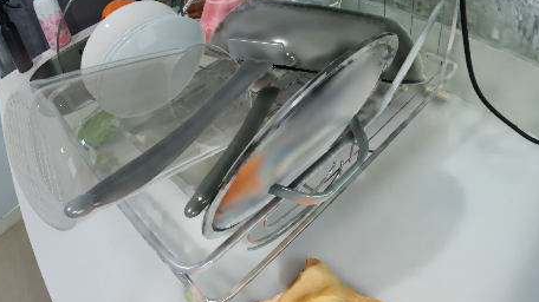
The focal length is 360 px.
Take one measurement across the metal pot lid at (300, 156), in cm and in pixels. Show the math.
Physical span ≈ 19.1 cm
Endpoints: (220, 236), (388, 69)
Span in the image = √((388 − 220)² + (236 − 69)²) = 237 px
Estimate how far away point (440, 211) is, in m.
0.368
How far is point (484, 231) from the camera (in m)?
0.344
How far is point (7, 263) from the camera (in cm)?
129.9
